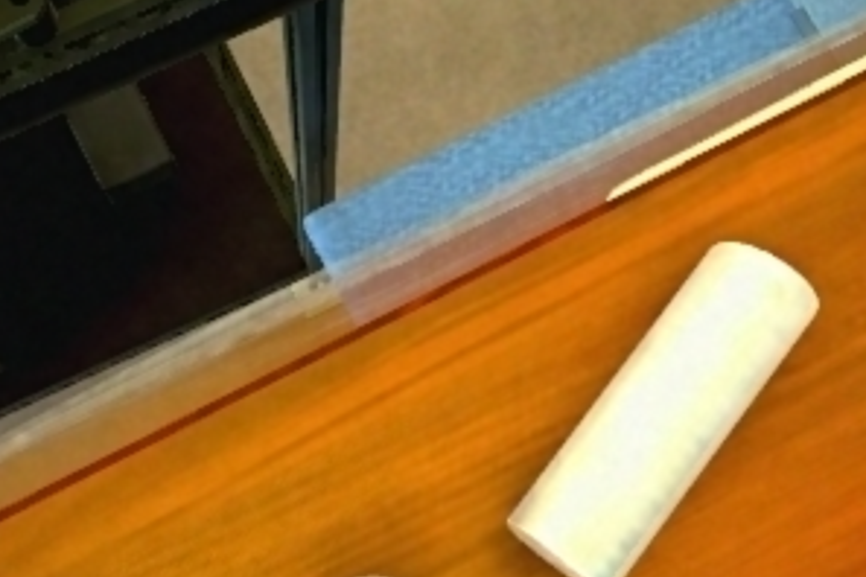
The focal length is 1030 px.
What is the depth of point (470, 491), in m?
0.265
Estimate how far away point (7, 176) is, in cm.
81.3
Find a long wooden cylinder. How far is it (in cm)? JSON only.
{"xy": [710, 345], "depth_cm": 24.1}
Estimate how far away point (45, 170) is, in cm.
81.4
